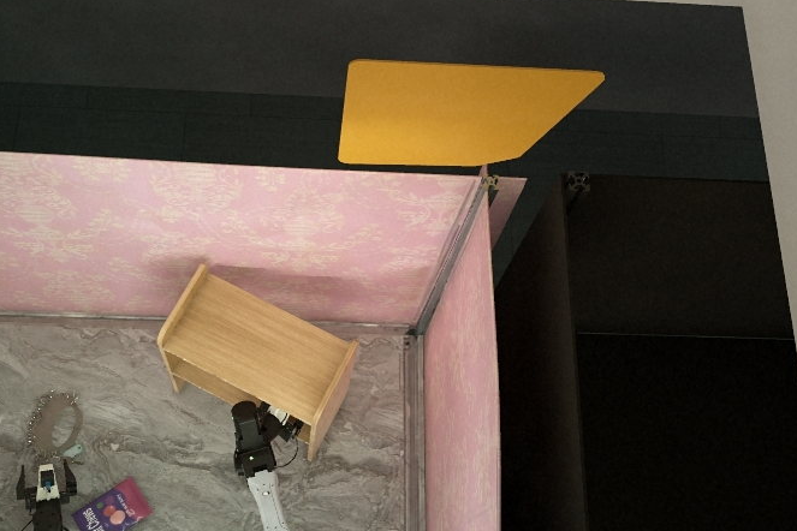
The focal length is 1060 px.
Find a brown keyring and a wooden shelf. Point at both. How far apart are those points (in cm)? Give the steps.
Brown keyring: at (49, 418), depth ≈ 266.4 cm
Wooden shelf: at (297, 380), depth ≈ 233.4 cm
Difference across the image ≈ 66.8 cm
Depth difference = 266.4 - 233.4 = 33.0 cm
Total distance = sqrt(difference across the image^2 + depth difference^2) = sqrt(66.8^2 + 33.0^2) = 74.5 cm
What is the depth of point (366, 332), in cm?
284.7
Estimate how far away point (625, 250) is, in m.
2.381
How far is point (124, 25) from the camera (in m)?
3.550
